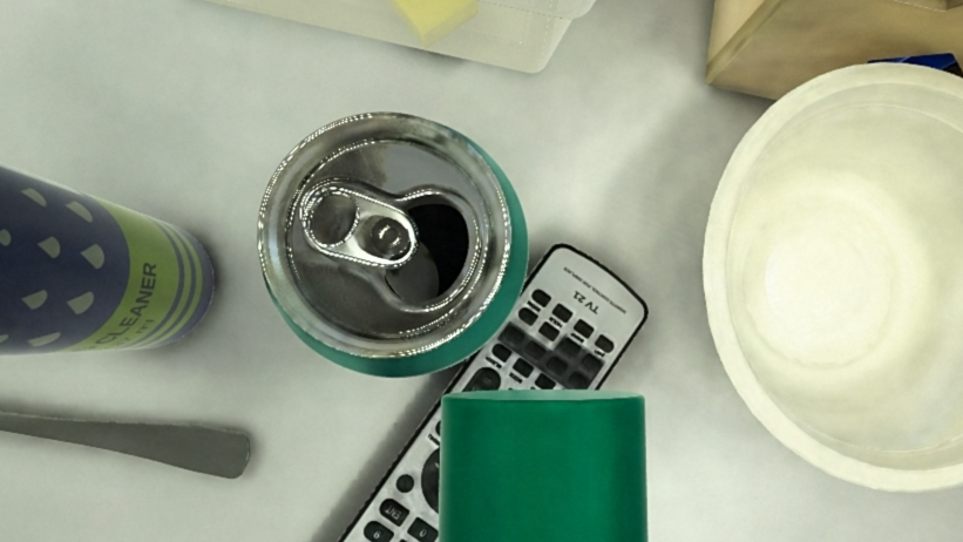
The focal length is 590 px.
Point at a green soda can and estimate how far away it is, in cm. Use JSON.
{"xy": [433, 211], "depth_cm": 23.9}
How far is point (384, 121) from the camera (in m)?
0.13
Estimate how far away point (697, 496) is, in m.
0.26
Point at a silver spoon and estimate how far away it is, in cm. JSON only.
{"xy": [225, 456], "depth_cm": 22.9}
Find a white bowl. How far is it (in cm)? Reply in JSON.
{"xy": [869, 349], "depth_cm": 26.5}
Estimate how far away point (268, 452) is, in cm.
23.5
